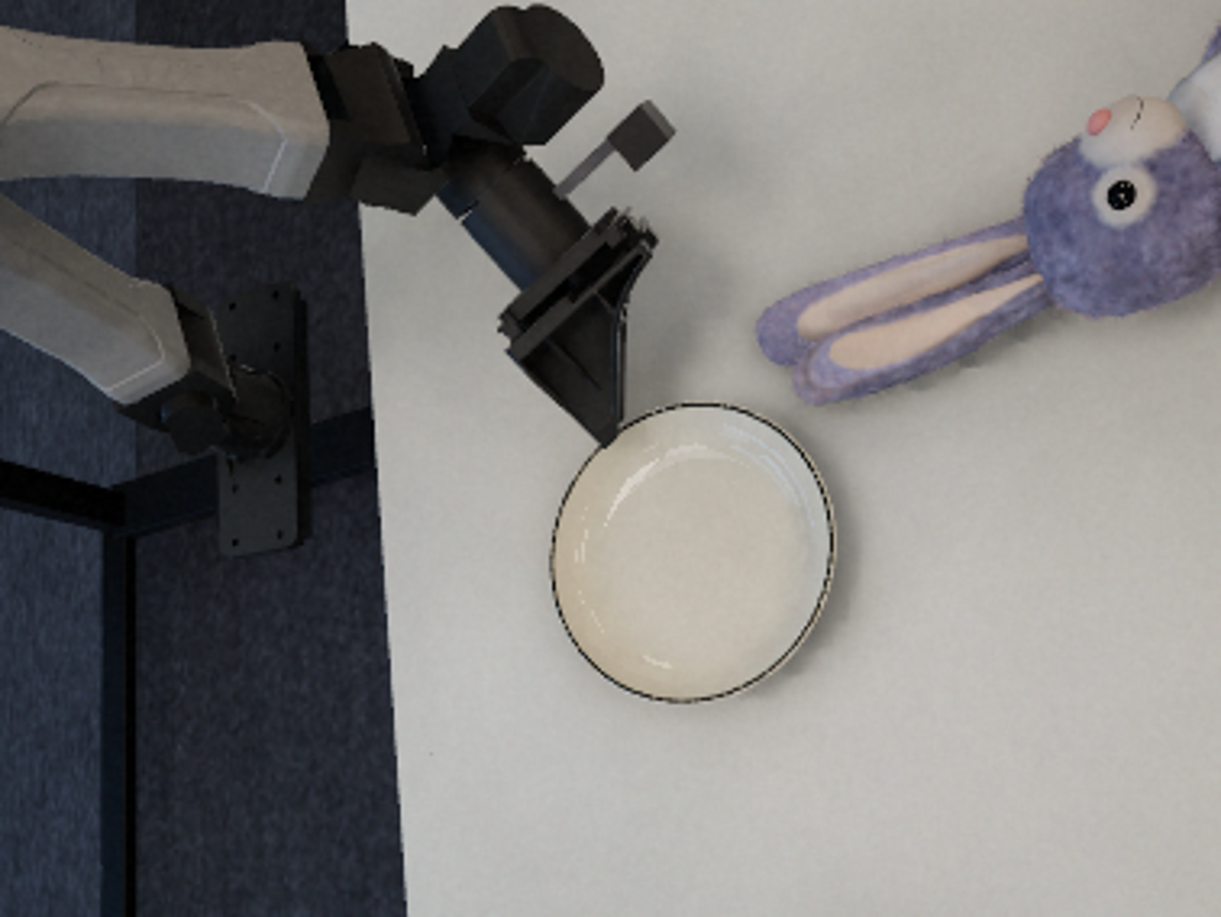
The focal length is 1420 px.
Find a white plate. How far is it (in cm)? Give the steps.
Location: (686, 508)
Endpoints: (585, 661), (800, 445)
Apparent span = sqrt((800 - 585)**2 + (661 - 445)**2) = 305 px
Actual span ~ 18.5 cm
Distance = focal length * actual span / apparent span = 1420 * 18.5 / 305 = 86.1 cm
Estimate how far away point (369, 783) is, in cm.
188.9
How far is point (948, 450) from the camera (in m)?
0.819
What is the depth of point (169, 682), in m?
2.065
